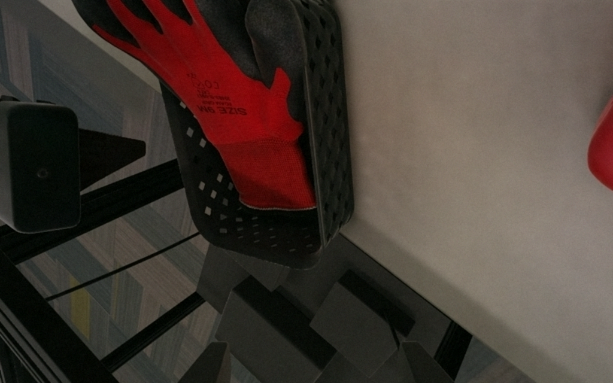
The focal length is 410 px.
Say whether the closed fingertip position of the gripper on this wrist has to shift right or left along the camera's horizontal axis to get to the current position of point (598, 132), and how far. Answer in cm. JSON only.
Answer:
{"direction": "right", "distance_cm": 12.2}

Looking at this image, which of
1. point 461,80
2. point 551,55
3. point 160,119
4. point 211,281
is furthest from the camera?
point 160,119

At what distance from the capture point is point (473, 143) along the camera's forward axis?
0.860 feet

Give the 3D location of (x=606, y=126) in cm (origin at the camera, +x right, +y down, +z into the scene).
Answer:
(12.4, -2.7, 17.1)

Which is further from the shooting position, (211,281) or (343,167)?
(211,281)

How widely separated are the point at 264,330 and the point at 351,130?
0.477 m

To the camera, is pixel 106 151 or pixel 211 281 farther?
pixel 211 281

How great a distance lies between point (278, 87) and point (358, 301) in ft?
1.306

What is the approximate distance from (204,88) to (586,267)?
27.2 centimetres

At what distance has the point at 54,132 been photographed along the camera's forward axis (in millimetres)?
183

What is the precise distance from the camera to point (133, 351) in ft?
2.503

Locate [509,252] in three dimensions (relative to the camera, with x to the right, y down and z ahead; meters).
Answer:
(0.136, 0.041, 0.275)

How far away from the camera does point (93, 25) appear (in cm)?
26.0

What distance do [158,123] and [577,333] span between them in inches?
64.59

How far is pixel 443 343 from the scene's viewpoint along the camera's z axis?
49.2 cm

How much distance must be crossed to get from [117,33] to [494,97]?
0.241m

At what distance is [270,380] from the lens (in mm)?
729

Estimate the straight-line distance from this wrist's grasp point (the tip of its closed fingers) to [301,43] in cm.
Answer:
17.7

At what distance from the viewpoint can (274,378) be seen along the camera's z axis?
71.9cm

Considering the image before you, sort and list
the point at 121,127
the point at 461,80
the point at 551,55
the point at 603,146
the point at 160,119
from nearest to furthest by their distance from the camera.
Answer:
the point at 603,146 < the point at 551,55 < the point at 461,80 < the point at 160,119 < the point at 121,127

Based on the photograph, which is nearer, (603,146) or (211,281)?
(603,146)

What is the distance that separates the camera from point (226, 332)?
752 millimetres

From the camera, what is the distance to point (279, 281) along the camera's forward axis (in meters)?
0.673

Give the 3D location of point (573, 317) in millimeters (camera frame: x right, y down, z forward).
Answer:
(174, 82, 267)

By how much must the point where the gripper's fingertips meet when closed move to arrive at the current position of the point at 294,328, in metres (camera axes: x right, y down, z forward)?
(-0.022, 0.186, 0.576)

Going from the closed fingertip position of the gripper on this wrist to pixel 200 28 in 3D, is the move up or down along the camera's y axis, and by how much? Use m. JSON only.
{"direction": "up", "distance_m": 0.135}

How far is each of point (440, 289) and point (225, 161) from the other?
0.661 ft
